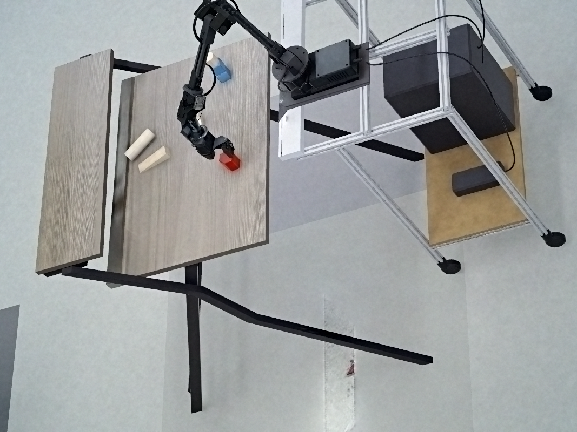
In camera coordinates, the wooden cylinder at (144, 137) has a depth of 15.2 ft.
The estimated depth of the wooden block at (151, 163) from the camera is 15.1 ft.
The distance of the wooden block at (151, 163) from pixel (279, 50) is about 1.6 ft.
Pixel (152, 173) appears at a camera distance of 15.0 ft.
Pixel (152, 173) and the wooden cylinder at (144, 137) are 0.3 ft apart.
